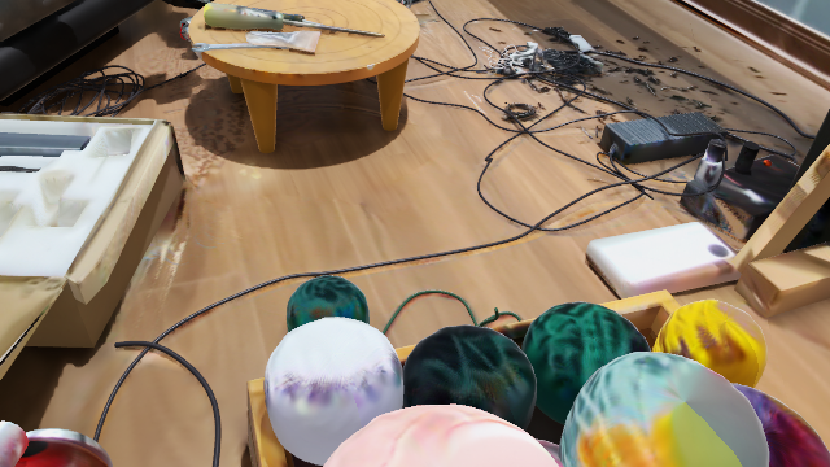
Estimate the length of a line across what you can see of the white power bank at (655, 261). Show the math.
True size ≈ 17.5 cm
Endpoints: (598, 272), (732, 248)
Size in the image = √((732 - 598)² + (272 - 248)²) = 136 px
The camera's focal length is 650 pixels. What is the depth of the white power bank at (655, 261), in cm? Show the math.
Depth = focal length · true size / size in the image = 650 · 17.5 / 136 = 83.6 cm
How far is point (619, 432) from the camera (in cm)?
33.8
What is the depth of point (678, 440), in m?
0.330
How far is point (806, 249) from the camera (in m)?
0.787
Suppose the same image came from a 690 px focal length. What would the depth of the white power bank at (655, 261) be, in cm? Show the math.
Depth = focal length · true size / size in the image = 690 · 17.5 / 136 = 88.8 cm
